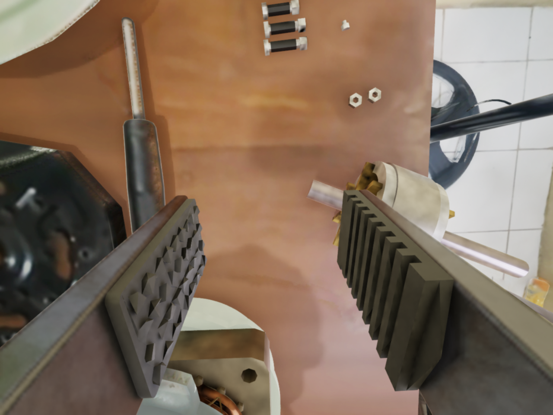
From the viewpoint of this photo, the black screwdriver located at 142,181 is 131 mm away.
The distance separating the black screwdriver located at 142,181 and pixel 128,310 is roughly 112 mm.
Pixel 483,258 sits 125 mm from the camera.
